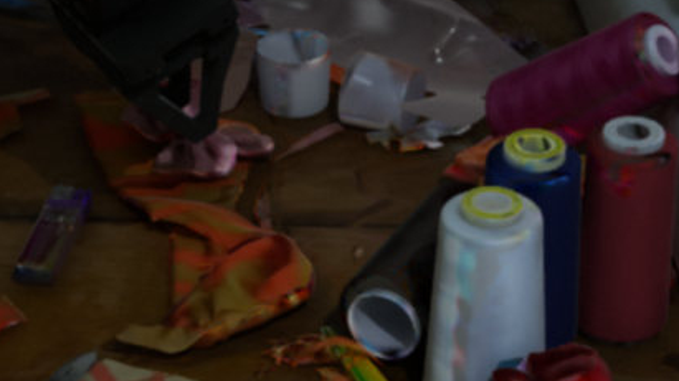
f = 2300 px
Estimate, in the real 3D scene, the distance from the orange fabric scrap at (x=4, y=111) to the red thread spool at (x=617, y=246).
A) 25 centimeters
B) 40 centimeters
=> B) 40 centimeters
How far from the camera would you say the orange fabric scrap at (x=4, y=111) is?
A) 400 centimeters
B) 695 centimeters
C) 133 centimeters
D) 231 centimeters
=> C) 133 centimeters
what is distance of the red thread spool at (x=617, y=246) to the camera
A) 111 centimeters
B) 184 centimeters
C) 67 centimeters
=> A) 111 centimeters
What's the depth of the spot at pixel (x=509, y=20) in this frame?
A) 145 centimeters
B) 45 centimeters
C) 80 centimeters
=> A) 145 centimeters
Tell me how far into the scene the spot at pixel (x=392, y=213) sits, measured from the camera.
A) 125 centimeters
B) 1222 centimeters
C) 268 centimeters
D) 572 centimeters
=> A) 125 centimeters
